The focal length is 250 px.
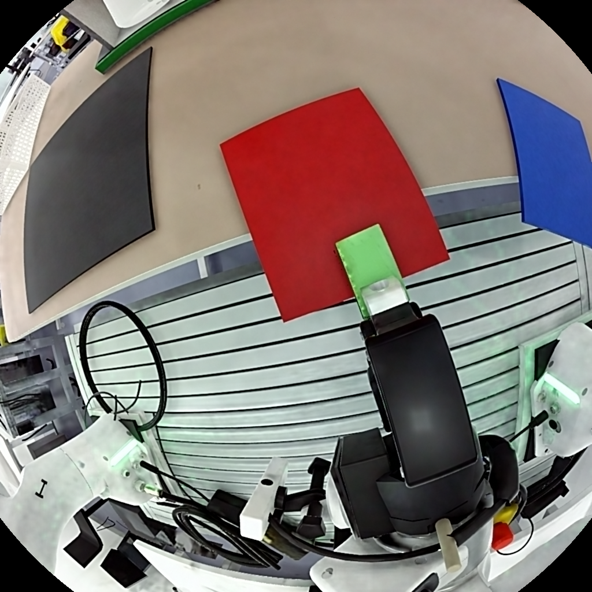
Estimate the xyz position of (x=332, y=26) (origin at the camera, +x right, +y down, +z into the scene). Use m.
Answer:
(0.034, -0.250, 0.139)

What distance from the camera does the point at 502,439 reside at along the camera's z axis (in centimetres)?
12.7

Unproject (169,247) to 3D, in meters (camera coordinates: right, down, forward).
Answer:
(-0.097, -0.038, 0.177)

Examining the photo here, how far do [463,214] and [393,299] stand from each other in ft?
0.980

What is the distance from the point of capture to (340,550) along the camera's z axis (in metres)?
0.102

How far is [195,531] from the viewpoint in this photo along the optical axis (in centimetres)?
34.7

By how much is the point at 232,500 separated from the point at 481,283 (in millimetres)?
517

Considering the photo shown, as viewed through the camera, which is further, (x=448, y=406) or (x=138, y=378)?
(x=138, y=378)

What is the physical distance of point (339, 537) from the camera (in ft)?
0.740

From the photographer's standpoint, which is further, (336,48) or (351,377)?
(351,377)

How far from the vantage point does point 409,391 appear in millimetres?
73

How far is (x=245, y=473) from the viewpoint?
34.5 centimetres

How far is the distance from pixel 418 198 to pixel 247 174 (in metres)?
0.113

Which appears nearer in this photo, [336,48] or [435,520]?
[435,520]

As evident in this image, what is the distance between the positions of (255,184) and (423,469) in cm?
17.5

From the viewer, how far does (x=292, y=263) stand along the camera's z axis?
15.5cm

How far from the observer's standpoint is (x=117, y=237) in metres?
0.184
